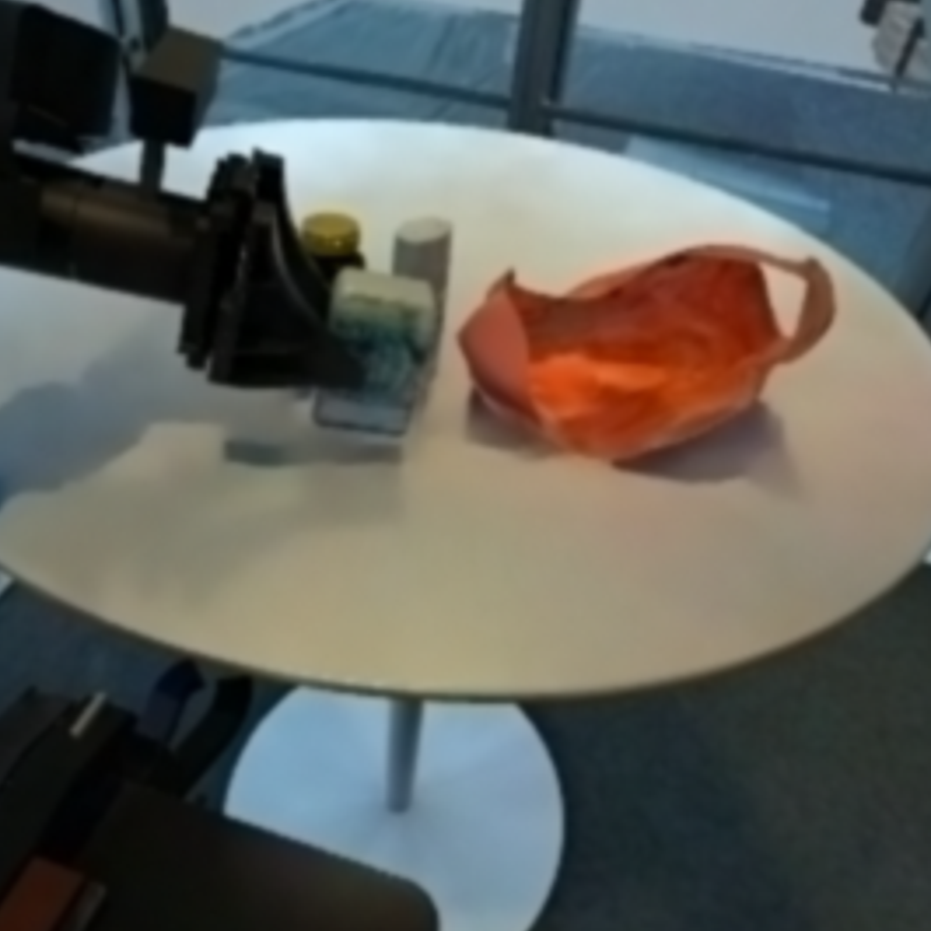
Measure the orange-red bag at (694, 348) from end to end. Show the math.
Real size: about 22.7 cm
Edges: (469, 374), (825, 334)
Size in pixels = sqrt((825 - 469)^2 + (374 - 334)^2) = 358 px
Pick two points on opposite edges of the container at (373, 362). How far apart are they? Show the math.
Real size: about 9.8 cm
Edges: (359, 433), (391, 273)
Size in pixels = sqrt((391 - 359)^2 + (433 - 273)^2) = 163 px
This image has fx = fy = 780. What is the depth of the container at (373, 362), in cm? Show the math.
Depth = focal length * real size / size in pixels = 780 * 9.8 / 163 = 46.9 cm
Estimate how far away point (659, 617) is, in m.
0.426
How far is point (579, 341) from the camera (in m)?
0.652
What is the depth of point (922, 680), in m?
1.711
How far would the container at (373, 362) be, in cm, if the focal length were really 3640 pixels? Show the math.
Depth = focal length * real size / size in pixels = 3640 * 9.8 / 163 = 218.8 cm
